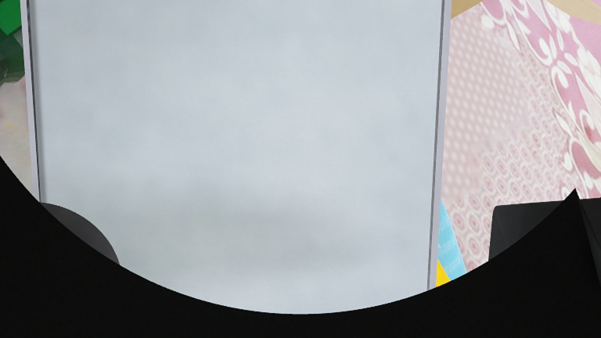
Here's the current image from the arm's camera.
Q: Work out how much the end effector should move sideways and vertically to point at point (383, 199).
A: 0.030 metres to the right and 0.005 metres up
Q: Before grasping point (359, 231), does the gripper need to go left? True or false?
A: False
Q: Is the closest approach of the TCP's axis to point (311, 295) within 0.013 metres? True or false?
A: False
